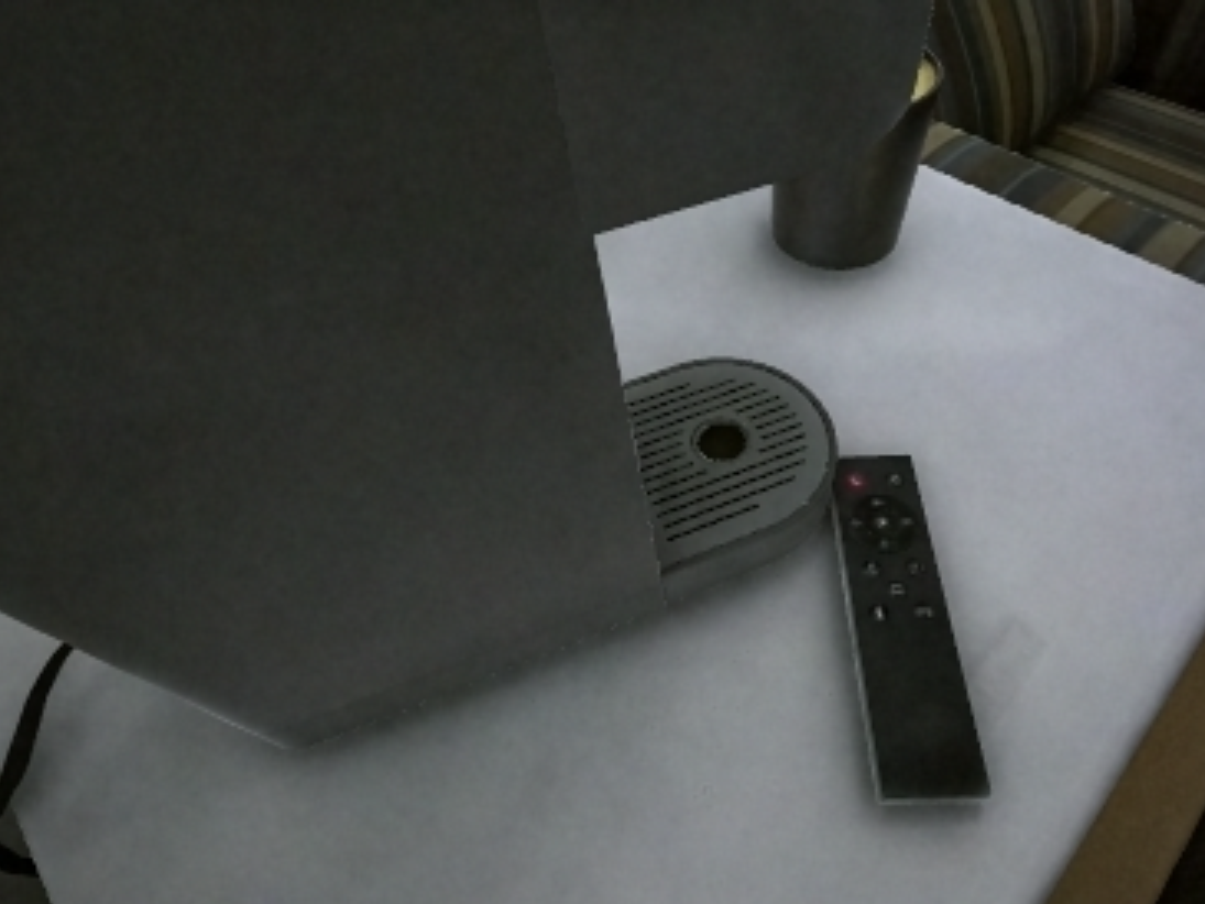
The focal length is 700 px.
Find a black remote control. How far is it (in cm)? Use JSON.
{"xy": [932, 734], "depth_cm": 26.0}
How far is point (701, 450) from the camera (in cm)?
32.5
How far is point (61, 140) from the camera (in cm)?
10.1
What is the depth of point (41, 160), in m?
0.102
